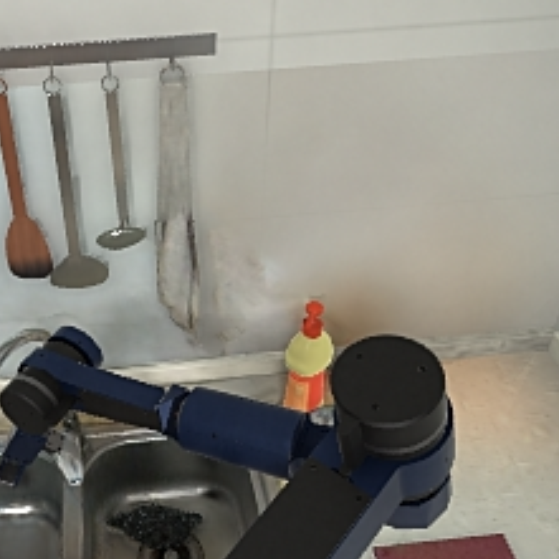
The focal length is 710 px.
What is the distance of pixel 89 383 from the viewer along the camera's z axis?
0.678 meters

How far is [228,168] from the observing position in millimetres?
1084

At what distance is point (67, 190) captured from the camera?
0.996 metres

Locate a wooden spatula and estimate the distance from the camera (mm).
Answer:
(26, 251), 1061 mm

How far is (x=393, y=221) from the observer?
1.223 metres

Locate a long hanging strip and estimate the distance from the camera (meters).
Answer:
(178, 198), 1.069 meters

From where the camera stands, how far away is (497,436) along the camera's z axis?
1.300 metres

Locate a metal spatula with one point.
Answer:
(74, 269)

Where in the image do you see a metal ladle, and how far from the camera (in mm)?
(110, 241), 1060 mm

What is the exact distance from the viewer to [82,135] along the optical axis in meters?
0.989

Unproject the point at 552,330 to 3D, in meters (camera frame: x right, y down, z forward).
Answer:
(0.503, 0.091, 1.467)

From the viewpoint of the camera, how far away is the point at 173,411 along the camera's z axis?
652 mm

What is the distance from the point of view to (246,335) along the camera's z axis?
1313mm

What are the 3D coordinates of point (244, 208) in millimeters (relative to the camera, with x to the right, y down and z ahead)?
(-64, -116, 1137)
